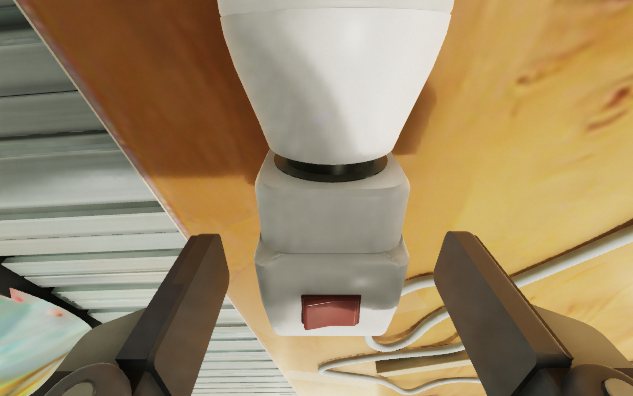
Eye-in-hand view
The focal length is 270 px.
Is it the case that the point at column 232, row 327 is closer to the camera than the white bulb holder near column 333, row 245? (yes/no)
No
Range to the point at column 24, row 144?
~13.7 centimeters
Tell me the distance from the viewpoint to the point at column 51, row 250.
~18.3 centimeters
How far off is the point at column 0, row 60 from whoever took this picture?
~9.7 centimeters
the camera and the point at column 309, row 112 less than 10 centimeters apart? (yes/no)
Yes
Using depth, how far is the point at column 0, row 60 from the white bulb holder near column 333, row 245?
~13.7 centimeters
